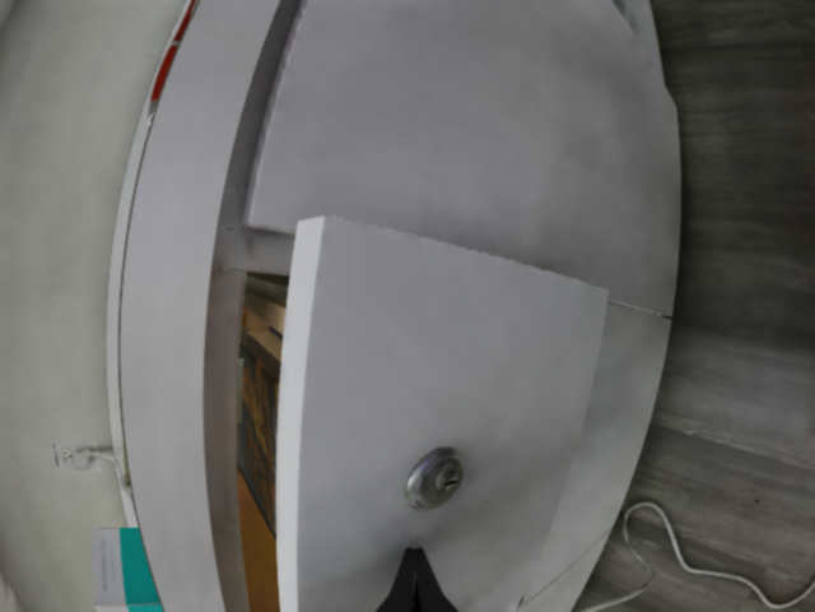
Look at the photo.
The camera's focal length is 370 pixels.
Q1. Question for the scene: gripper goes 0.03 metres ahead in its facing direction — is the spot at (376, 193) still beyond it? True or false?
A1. True

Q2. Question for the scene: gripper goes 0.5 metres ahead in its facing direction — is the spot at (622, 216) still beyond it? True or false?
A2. False

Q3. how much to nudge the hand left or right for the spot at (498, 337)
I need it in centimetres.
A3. Just about 2.8 centimetres right.

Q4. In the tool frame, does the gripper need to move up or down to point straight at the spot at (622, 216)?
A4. Go up.

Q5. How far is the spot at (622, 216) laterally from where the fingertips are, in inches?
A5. Roughly 9.5 inches right.

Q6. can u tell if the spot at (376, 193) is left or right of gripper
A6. Left!

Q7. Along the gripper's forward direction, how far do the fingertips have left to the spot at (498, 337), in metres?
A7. Looks like 0.006 metres.

